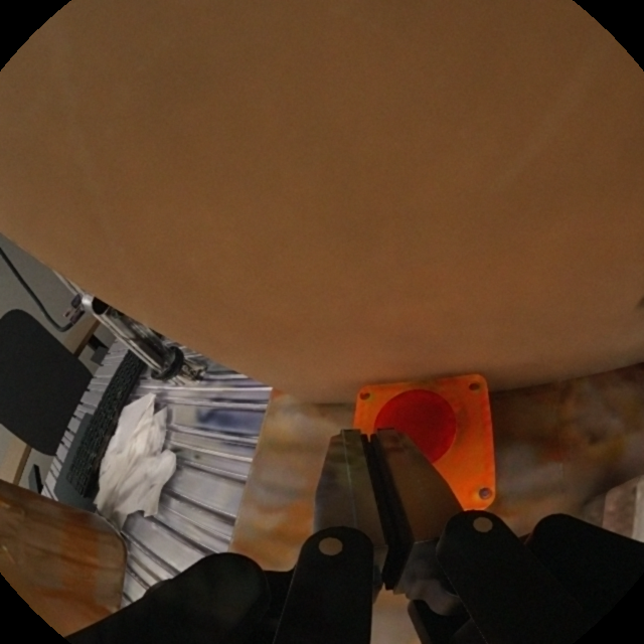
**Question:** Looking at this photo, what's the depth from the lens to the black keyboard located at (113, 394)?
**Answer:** 0.408 m

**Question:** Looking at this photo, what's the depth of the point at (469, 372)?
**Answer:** 0.143 m

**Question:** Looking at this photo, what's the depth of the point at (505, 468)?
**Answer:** 0.143 m

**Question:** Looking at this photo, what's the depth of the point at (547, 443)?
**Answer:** 0.137 m

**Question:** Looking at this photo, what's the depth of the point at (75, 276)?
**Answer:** 0.081 m

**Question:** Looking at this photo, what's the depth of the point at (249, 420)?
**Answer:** 0.269 m

